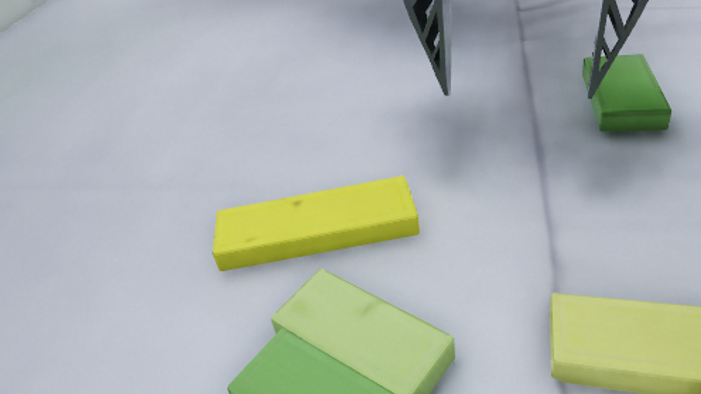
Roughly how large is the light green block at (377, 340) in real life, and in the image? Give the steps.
Physical size ≈ 6.2 cm
Opposite edges: (292, 296), (443, 375)
Size in the image = √((443 - 292)² + (375 - 296)²) = 170 px
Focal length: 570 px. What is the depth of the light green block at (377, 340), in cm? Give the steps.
Depth = focal length × physical size / size in the image = 570 × 6.2 / 170 = 20.8 cm
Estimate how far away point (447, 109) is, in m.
0.332
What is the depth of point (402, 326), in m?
0.201
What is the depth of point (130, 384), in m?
0.216
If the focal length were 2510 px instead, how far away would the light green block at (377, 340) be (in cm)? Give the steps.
Depth = focal length × physical size / size in the image = 2510 × 6.2 / 170 = 91.5 cm
